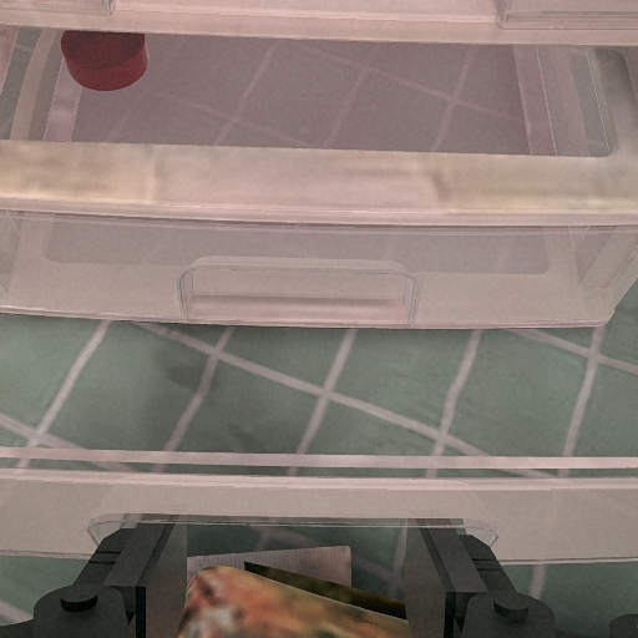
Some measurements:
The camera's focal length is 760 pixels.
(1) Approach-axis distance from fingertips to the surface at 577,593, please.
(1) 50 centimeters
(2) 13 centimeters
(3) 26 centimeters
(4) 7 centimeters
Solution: 4
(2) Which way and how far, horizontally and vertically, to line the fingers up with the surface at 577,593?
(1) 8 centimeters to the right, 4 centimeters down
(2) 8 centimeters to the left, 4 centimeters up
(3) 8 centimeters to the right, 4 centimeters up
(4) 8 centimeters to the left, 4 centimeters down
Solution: 1
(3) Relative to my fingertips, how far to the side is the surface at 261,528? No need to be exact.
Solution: 1 centimeter to the left
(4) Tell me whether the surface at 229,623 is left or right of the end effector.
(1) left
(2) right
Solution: 1
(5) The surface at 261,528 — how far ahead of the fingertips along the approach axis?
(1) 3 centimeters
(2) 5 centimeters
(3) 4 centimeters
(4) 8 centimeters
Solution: 4
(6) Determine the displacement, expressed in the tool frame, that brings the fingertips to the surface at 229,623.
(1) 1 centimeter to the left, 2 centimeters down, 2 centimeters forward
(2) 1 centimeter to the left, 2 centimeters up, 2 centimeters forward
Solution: 1
